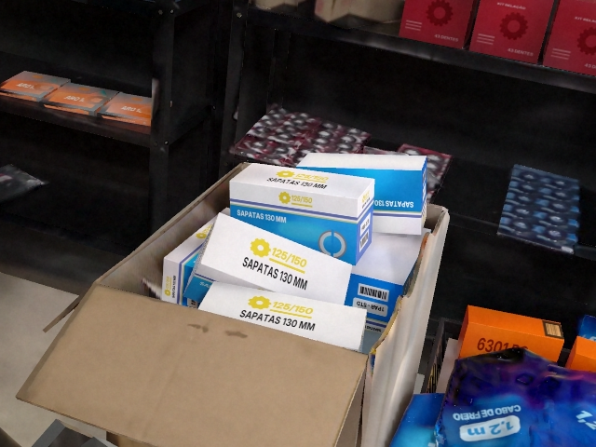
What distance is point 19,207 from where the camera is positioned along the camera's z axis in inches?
74.25

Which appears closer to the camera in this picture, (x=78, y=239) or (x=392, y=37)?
(x=392, y=37)

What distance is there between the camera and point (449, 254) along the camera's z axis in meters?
1.884

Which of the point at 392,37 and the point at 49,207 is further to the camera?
the point at 49,207

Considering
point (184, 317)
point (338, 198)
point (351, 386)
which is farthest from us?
point (338, 198)

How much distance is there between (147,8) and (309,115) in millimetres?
483

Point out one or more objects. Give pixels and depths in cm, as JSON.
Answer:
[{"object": "white blue box", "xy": [241, 246], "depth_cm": 60.1}, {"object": "orange flat box", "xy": [21, 88], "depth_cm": 175.4}, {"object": "blue bag", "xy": [481, 386], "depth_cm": 74.2}]

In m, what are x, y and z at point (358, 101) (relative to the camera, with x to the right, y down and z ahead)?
(0.143, -0.285, 1.790)

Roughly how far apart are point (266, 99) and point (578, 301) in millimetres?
897

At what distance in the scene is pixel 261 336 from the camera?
524 mm

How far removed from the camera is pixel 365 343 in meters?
0.648

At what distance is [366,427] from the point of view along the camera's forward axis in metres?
0.549

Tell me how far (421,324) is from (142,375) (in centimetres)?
34.4

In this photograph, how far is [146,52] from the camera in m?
1.902

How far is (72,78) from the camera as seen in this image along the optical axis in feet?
6.223

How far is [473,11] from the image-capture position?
138.1 centimetres

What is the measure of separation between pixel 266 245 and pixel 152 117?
42.28 inches

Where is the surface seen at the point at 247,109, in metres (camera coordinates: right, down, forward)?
(-0.125, -0.282, 1.884)
